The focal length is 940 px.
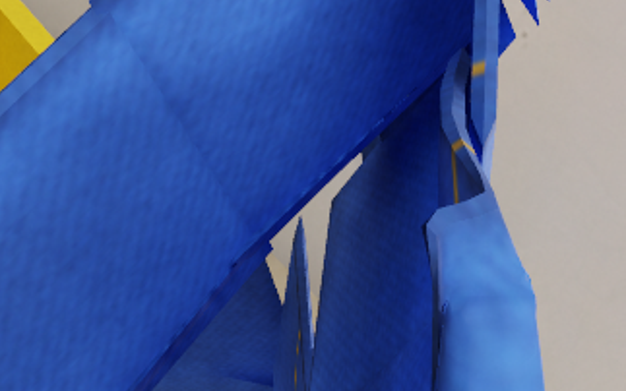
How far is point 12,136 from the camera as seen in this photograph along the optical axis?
0.150m

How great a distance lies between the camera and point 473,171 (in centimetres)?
11.7

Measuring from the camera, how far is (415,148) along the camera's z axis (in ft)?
0.829

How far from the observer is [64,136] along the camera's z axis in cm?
15.8

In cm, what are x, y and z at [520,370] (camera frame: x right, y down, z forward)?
(2.1, 1.8, 9.5)

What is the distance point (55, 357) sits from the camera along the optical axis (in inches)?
6.91

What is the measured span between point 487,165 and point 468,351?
0.212 ft

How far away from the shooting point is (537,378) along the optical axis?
96mm

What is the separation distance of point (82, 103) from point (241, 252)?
0.057 metres

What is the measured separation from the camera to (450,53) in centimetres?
23.1

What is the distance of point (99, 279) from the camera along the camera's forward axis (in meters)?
0.176

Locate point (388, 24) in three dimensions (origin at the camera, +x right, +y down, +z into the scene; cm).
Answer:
(1.7, -3.7, 20.7)

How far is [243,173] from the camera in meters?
0.195

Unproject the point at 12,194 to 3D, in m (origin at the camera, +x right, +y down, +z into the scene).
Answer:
(-0.047, 0.000, 0.154)

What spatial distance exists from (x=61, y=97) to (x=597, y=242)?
1.581 ft

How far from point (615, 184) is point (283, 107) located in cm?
41.6
